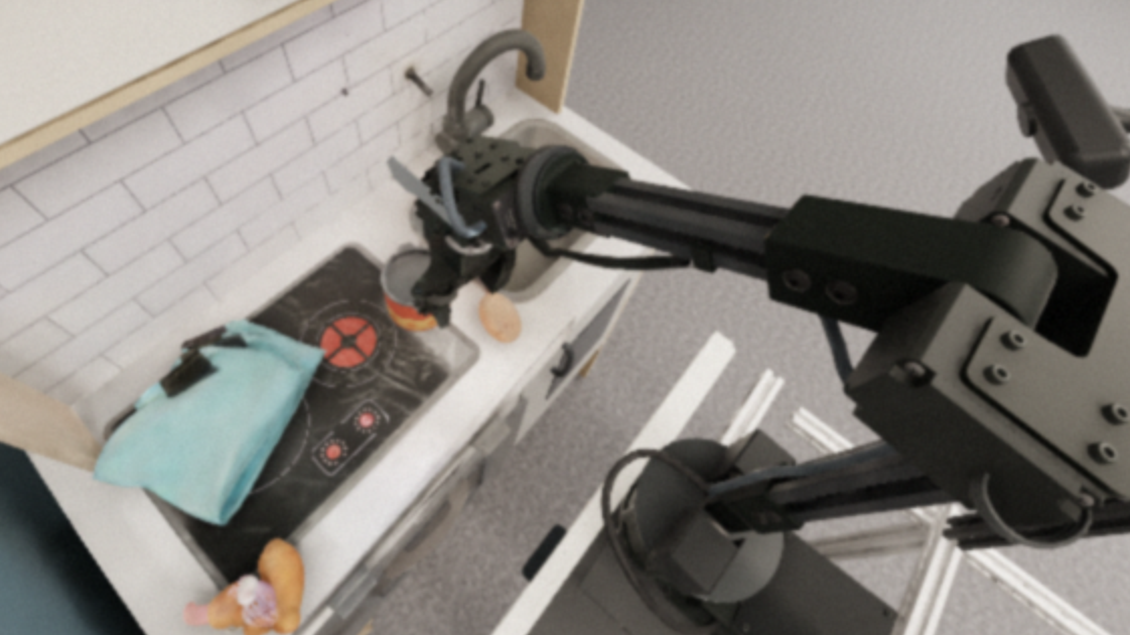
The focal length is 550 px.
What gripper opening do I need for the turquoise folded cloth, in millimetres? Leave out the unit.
109
